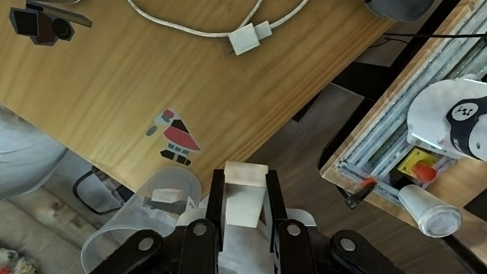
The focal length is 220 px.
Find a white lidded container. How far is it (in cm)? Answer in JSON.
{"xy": [430, 211], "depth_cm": 50.3}
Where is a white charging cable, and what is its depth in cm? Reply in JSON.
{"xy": [265, 26], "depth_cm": 24.5}
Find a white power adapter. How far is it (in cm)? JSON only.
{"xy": [246, 37], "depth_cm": 24.5}
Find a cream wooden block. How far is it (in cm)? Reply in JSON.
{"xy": [248, 184], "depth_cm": 11.7}
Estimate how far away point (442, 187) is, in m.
0.650
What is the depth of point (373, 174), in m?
0.597
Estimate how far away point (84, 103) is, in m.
0.304
